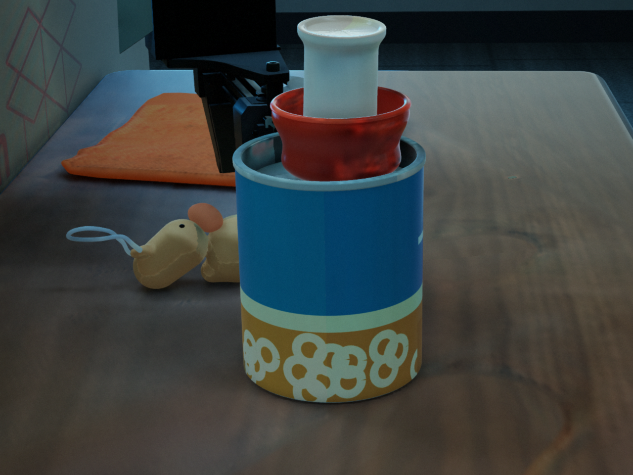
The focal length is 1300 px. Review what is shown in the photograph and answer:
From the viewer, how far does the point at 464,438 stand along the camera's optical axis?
41.7cm

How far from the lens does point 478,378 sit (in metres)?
0.456

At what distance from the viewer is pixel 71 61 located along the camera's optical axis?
809 mm

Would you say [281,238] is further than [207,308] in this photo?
No

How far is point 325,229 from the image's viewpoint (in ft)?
1.368

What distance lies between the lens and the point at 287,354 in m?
0.437

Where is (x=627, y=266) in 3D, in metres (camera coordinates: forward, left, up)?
(0.549, -0.131, -0.012)

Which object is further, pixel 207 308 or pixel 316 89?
pixel 207 308

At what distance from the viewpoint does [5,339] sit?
493 mm

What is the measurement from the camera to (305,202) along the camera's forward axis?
16.33 inches

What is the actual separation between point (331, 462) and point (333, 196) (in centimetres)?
8.3

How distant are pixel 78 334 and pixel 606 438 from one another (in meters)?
0.202

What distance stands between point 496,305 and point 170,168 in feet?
0.708

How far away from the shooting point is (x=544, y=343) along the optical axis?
481 mm

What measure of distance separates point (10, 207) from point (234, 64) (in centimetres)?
19.2

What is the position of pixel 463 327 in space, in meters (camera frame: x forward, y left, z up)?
(0.495, -0.056, -0.034)

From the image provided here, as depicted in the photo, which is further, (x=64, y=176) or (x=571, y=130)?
(x=571, y=130)
